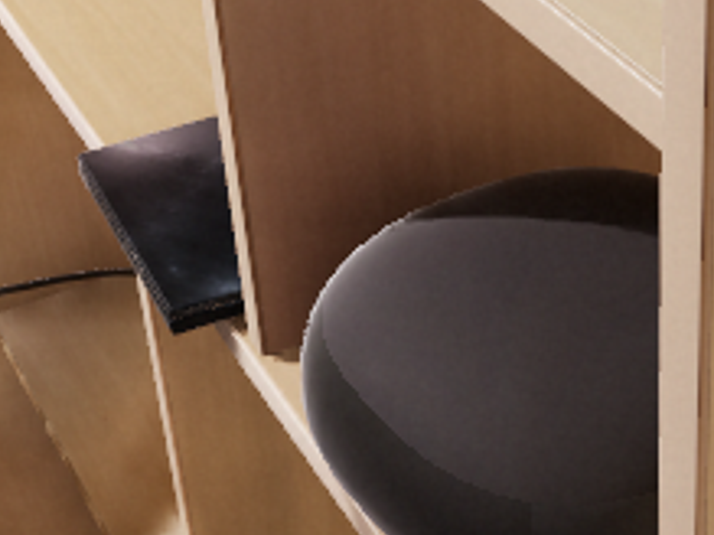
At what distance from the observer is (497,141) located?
94.6 cm

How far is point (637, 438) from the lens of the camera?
73.9 centimetres

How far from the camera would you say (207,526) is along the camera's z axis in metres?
1.265

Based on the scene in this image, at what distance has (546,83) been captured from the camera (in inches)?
37.04

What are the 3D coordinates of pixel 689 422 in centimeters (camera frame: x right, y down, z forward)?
(8.9, 4.2, 51.2)

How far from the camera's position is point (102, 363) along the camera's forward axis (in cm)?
171.2

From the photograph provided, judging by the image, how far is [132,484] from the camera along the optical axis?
1.578 m

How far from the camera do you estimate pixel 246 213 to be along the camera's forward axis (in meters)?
0.902

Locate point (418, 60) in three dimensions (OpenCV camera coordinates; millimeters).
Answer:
(29, -98, 900)

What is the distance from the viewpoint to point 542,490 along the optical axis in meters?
0.737

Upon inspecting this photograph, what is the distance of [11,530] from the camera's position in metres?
1.580
